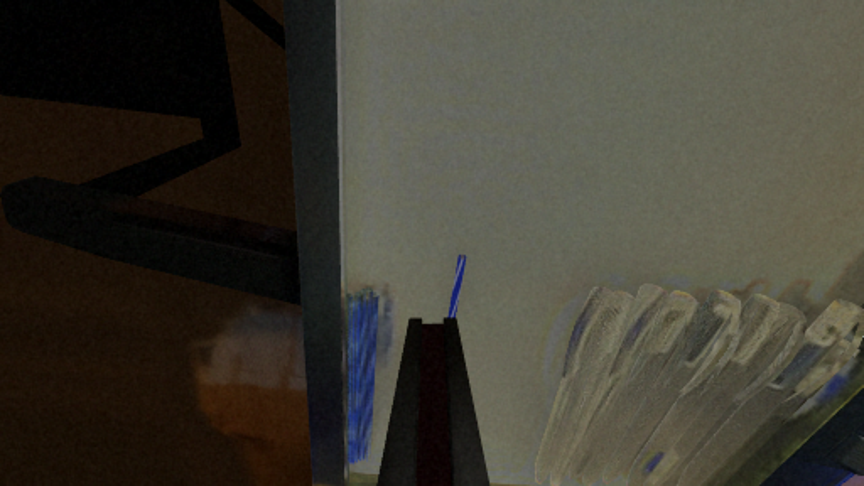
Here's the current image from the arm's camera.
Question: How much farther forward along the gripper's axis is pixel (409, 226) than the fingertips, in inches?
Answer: 1.5 in

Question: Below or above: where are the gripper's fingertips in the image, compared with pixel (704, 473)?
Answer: above

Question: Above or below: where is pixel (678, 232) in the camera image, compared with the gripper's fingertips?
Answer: above

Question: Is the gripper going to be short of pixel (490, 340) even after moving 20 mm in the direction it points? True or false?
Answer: true

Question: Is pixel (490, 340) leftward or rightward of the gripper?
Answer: right

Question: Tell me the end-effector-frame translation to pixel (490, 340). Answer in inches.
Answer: 1.0 in to the right, 1.2 in down, 1.7 in forward

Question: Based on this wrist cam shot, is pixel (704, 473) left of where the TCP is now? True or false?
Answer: false

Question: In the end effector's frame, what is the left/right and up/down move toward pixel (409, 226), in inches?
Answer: 0.3 in to the left, 0.9 in up

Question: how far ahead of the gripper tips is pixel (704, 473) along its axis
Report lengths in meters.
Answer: 0.036 m

